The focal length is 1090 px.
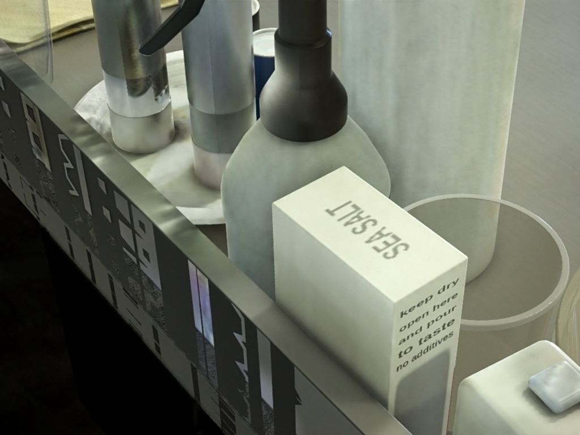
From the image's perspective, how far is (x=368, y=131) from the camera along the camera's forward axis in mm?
669

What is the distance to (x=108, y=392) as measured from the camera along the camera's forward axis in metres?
1.546

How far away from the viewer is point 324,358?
568 mm

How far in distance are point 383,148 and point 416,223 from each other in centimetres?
13.8

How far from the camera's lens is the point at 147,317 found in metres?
0.737

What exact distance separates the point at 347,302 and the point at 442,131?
16.1 centimetres

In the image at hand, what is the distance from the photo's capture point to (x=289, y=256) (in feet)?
1.846

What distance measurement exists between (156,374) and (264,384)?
0.674 m

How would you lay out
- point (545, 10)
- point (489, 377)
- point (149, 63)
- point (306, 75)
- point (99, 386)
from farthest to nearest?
1. point (99, 386)
2. point (545, 10)
3. point (149, 63)
4. point (306, 75)
5. point (489, 377)

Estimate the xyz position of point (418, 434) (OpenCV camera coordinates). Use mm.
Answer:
(69, 117, 586)

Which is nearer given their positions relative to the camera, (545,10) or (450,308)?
(450,308)

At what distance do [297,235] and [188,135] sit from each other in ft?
1.159

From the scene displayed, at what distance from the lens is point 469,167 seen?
2.213 feet

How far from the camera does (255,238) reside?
24.61 inches

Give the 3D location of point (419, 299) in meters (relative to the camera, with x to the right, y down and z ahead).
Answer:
(0.061, 0.038, 0.511)

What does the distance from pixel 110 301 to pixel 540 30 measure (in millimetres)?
472

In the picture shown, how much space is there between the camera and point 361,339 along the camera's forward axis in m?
0.538

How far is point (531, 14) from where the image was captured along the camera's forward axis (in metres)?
1.015

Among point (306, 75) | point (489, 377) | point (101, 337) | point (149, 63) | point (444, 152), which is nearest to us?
point (489, 377)

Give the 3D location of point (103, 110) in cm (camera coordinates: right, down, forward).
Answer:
(-15.2, -8.7, 89.0)

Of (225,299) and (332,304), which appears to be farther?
(225,299)

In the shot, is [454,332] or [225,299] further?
[225,299]

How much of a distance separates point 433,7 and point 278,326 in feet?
0.632
